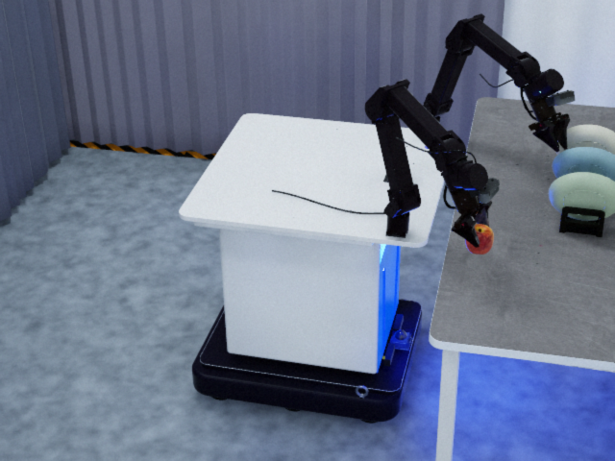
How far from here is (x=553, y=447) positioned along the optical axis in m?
3.38

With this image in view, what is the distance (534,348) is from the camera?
2577 mm

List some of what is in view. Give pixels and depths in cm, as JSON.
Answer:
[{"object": "green plate", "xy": [572, 186], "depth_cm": 290.9}, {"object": "apple", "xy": [486, 233], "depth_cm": 276.6}, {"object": "black plate rack", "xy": [573, 223], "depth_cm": 298.0}]

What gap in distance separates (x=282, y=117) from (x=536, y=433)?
131.3 centimetres

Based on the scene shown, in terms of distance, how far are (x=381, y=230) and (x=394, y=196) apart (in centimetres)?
14.2

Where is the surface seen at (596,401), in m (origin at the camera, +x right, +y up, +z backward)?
(0.939, -0.558, -3.550)

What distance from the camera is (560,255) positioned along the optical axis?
9.541 ft

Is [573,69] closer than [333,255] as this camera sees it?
No

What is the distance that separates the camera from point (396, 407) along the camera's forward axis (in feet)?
11.23

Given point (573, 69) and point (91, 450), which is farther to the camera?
point (573, 69)

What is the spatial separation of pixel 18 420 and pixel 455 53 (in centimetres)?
180.4

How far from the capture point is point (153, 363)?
3754mm

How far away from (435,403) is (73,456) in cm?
116.3

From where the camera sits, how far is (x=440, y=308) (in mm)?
2716

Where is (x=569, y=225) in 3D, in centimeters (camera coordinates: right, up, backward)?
(71.6, 1.4, -298.5)

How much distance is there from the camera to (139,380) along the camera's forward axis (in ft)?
12.06

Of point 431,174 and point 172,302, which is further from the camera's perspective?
point 172,302

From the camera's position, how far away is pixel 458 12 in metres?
4.38
